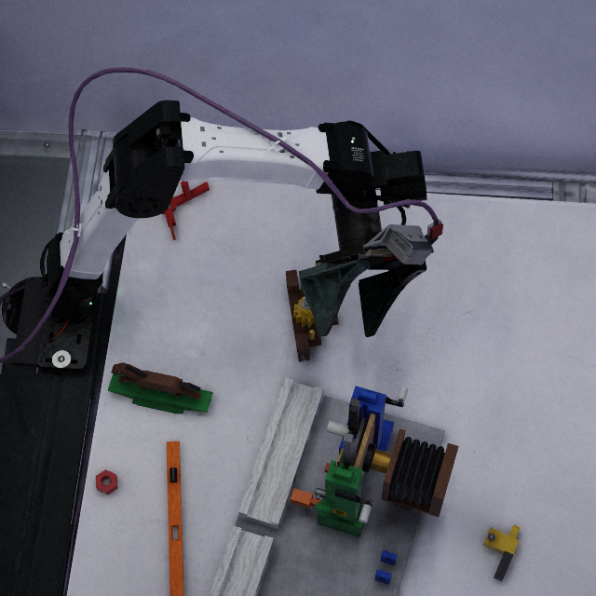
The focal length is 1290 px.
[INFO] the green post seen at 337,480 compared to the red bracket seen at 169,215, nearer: The green post.
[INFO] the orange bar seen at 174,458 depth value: 1.8 m.
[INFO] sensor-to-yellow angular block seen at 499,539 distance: 1.7 m.
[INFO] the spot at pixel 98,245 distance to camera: 1.7 m.
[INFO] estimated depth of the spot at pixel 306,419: 1.8 m.
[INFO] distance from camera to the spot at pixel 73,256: 1.7 m.
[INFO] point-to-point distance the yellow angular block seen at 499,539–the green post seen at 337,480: 0.3 m.
